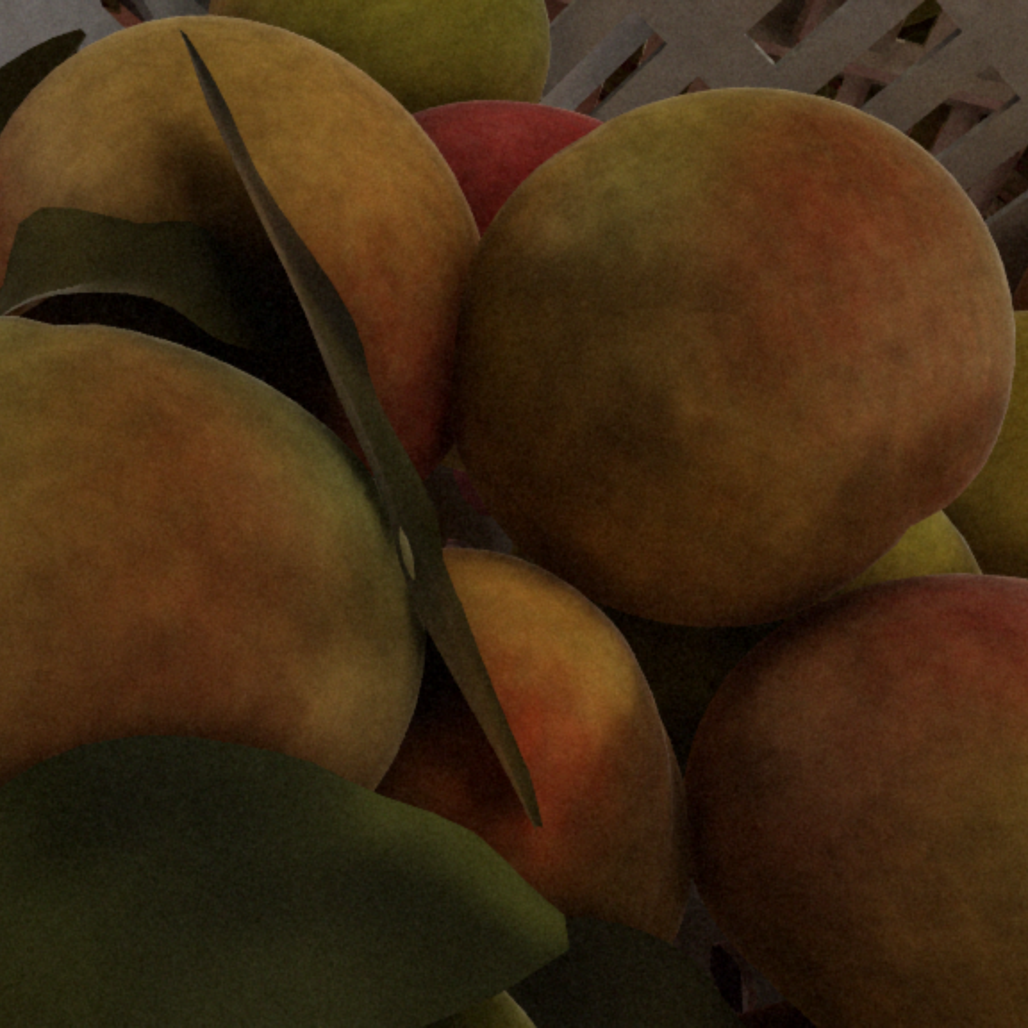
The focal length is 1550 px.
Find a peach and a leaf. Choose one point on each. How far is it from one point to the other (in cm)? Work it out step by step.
Peach: at (666, 422), depth ~ 14.1 cm
Leaf: at (193, 268), depth ~ 14.2 cm
Offset in the image plane ~ 4.5 cm
Depth offset = 14.2 - 14.1 = 0.1 cm
Total distance = sqrt(offset in the image plane**2 + depth offset**2) = sqrt(4.5**2 + 0.1**2) = 4.5 cm
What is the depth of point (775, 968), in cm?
14.6
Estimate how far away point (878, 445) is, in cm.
14.2
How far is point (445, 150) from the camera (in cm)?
19.8
